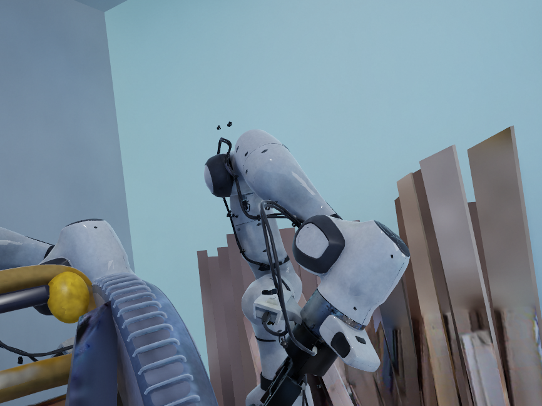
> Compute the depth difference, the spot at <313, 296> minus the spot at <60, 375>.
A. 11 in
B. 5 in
A
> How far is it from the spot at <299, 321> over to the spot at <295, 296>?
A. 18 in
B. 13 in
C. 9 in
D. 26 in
A
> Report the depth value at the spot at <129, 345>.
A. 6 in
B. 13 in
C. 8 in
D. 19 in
B
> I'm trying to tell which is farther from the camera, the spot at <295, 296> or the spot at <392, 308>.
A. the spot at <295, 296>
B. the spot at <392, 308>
B
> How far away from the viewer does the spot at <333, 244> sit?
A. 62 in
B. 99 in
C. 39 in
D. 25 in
D
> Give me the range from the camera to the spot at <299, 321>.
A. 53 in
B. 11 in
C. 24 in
C
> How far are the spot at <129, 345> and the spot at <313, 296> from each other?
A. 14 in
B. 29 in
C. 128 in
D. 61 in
A
